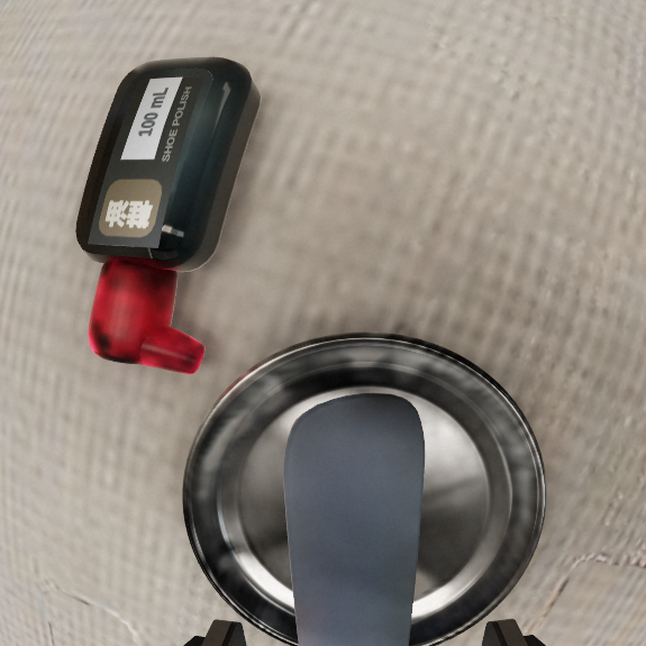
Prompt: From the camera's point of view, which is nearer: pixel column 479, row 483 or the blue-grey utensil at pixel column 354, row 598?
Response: The blue-grey utensil at pixel column 354, row 598, by the look of it.

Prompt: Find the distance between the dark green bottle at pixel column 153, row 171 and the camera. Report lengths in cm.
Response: I'd say 12.2 cm.

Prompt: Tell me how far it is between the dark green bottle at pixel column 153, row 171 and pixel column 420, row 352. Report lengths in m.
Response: It's about 0.106 m.

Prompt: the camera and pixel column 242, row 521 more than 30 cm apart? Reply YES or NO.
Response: NO

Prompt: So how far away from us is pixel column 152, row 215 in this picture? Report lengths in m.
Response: Close to 0.122 m.

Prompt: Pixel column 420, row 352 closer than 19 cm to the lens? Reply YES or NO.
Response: YES

